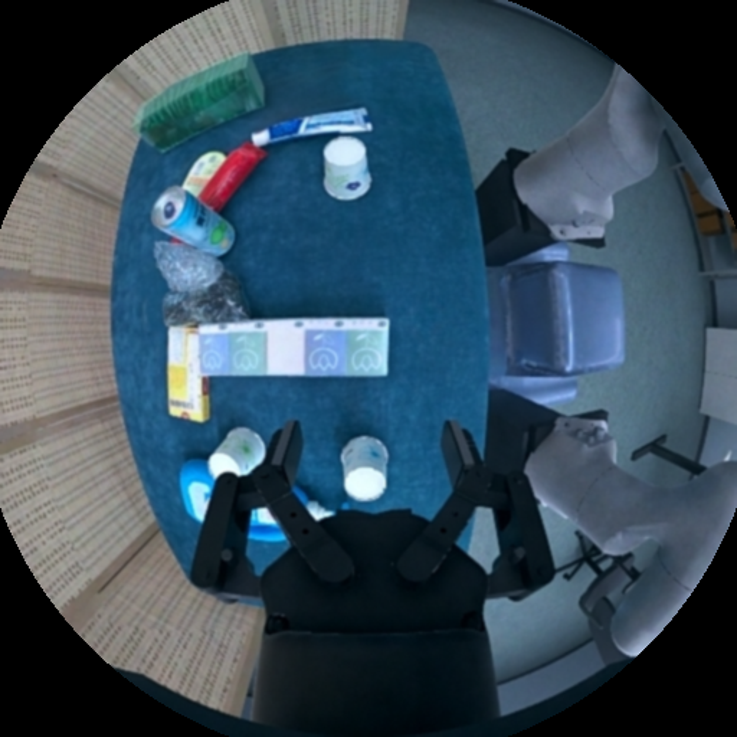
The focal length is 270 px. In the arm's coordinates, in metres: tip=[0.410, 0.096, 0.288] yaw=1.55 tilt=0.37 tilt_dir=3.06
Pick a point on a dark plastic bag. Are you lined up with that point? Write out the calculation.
Dark plastic bag: pixel (189, 304)
Where the gripper would land: (366, 371)
Error right in the picture ≈ -0.254 m
Error up in the picture ≈ 0.105 m
Picture right, in the arm's axes = (cos(yaw), sin(yaw)) = (cos(1.55), sin(1.55)) = (0.021, 1.000)
Picture up, in the arm's axes = (-sin(yaw), cos(yaw)) = (-1.000, 0.021)
Move = error right · picture right + error up · picture up = -0.254 · (0.021, 1.000) + 0.105 · (-1.000, 0.021) = (-0.110, -0.252) m
Goal = tip + move = (0.410, 0.096) + (-0.110, -0.252) = (0.300, -0.156) m
Length of the move = √((-0.110)² + (-0.252)²) = 0.275 m
Lined up (within 0.02 m)? 0.275 ≥ 0.02, so no
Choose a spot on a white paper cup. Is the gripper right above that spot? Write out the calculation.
White paper cup: pixel (343, 154)
Where the gripper would land: (366, 371)
Error right in the picture ≈ -0.031 m
Error up in the picture ≈ 0.294 m
Picture right, in the arm's axes = (cos(yaw), sin(yaw)) = (cos(1.55), sin(1.55)) = (0.021, 1.000)
Picture up, in the arm's axes = (-sin(yaw), cos(yaw)) = (-1.000, 0.021)
Move = error right · picture right + error up · picture up = -0.031 · (0.021, 1.000) + 0.294 · (-1.000, 0.021) = (-0.295, -0.025) m
Goal = tip + move = (0.410, 0.096) + (-0.295, -0.025) = (0.115, 0.071) m
Length of the move = √((-0.295)² + (-0.025)²) = 0.296 m
Lined up (within 0.02 m)? 0.296 ≥ 0.02, so no
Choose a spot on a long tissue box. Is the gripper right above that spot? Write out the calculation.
Long tissue box: pixel (295, 341)
Where the gripper would land: (366, 371)
Error right in the picture ≈ -0.091 m
Error up in the picture ≈ 0.045 m
Picture right, in the arm's axes = (cos(yaw), sin(yaw)) = (cos(1.55), sin(1.55)) = (0.021, 1.000)
Picture up, in the arm's axes = (-sin(yaw), cos(yaw)) = (-1.000, 0.021)
Move = error right · picture right + error up · picture up = -0.091 · (0.021, 1.000) + 0.045 · (-1.000, 0.021) = (-0.047, -0.090) m
Goal = tip + move = (0.410, 0.096) + (-0.047, -0.090) = (0.363, 0.006) m
Length of the move = √((-0.047)² + (-0.090)²) = 0.102 m
Lined up (within 0.02 m)? 0.102 ≥ 0.02, so no
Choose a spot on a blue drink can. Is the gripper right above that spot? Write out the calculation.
Blue drink can: pixel (176, 212)
Where the gripper would land: (366, 371)
Error right in the picture ≈ -0.220 m
Error up in the picture ≈ 0.205 m
Picture right, in the arm's axes = (cos(yaw), sin(yaw)) = (cos(1.55), sin(1.55)) = (0.021, 1.000)
Picture up, in the arm's axes = (-sin(yaw), cos(yaw)) = (-1.000, 0.021)
Move = error right · picture right + error up · picture up = -0.220 · (0.021, 1.000) + 0.205 · (-1.000, 0.021) = (-0.210, -0.216) m
Goal = tip + move = (0.410, 0.096) + (-0.210, -0.216) = (0.200, -0.120) m
Length of the move = √((-0.210)² + (-0.216)²) = 0.301 m
Lined up (within 0.02 m)? 0.301 ≥ 0.02, so no
